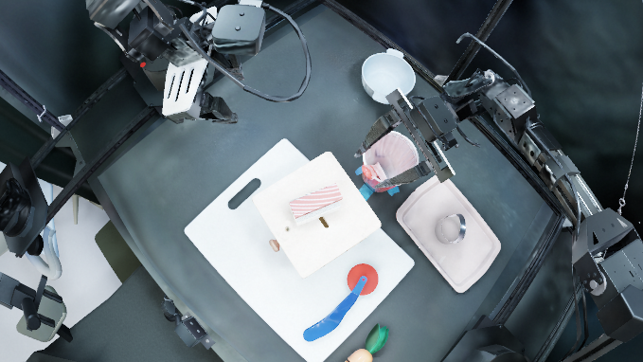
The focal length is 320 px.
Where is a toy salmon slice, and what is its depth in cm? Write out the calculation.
Pixel: (311, 199)
Edges: (291, 210), (339, 190)
Span in the image = sqrt((339 - 291)^2 + (210 - 190)^2) = 52 px
Physical span ≈ 7.6 cm
Depth = focal length * physical span / span in the image = 320 * 7.6 / 52 = 46.8 cm
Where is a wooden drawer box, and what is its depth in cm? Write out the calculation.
Pixel: (346, 225)
Edges: (270, 243), (355, 186)
Span in the image = sqrt((355 - 270)^2 + (243 - 186)^2) = 102 px
Physical span ≈ 16.8 cm
Depth = focal length * physical span / span in the image = 320 * 16.8 / 102 = 52.7 cm
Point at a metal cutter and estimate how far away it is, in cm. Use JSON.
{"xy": [461, 222], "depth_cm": 53.6}
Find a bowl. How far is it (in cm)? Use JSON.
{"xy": [376, 81], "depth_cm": 69.5}
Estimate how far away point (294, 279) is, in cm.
56.1
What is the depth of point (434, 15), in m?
0.570
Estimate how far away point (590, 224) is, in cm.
23.5
